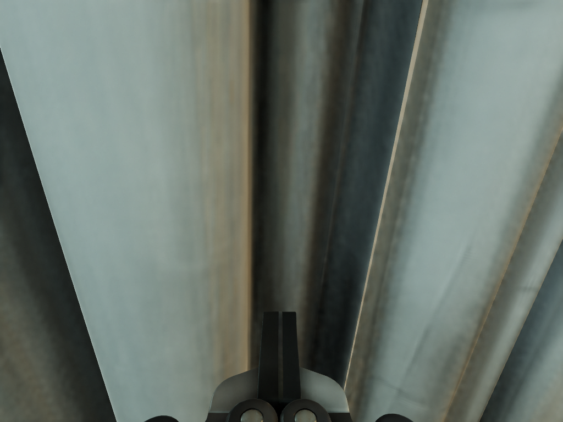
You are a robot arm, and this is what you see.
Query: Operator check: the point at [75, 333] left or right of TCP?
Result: left
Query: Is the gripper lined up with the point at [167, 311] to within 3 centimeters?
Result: no
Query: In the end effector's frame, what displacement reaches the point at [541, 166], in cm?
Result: right 17.0 centimeters, then up 4.0 centimeters, then forward 10.9 centimeters
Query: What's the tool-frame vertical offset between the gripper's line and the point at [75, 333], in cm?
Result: down 8.4 centimeters
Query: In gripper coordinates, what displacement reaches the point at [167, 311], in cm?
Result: left 5.8 centimeters, then down 2.1 centimeters, then forward 4.1 centimeters
